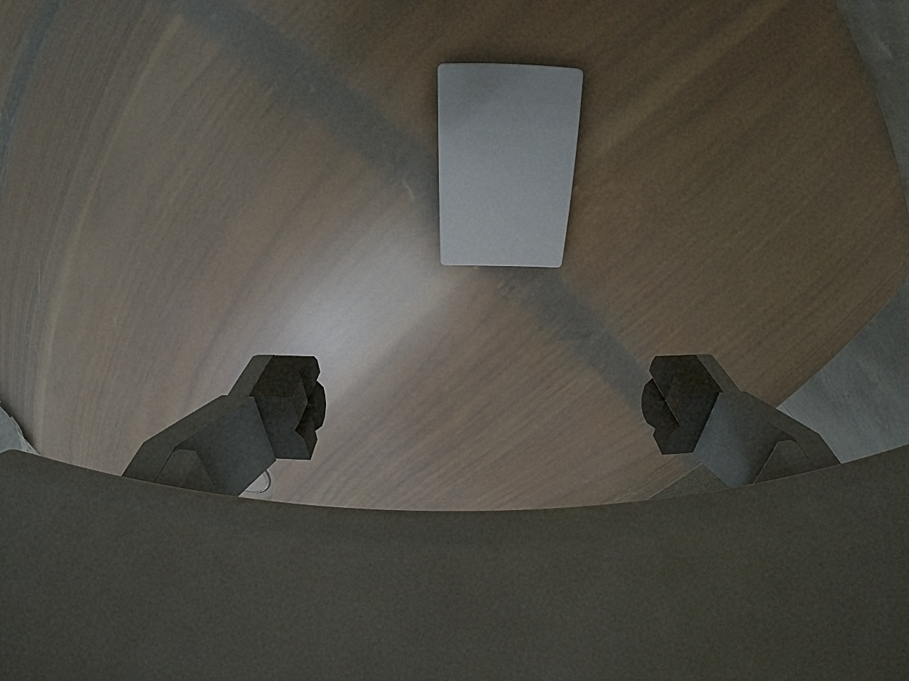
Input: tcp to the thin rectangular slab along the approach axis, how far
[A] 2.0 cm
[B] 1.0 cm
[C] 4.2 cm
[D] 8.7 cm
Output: [D]
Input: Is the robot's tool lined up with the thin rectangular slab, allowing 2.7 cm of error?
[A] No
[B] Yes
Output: [A]
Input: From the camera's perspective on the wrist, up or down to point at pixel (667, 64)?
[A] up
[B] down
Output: [A]
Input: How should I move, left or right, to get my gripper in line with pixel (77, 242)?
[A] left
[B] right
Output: [A]
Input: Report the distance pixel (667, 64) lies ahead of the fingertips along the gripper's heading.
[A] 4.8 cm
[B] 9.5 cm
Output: [B]
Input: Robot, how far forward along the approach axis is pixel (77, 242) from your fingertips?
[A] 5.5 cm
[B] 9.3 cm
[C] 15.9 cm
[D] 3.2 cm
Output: [B]
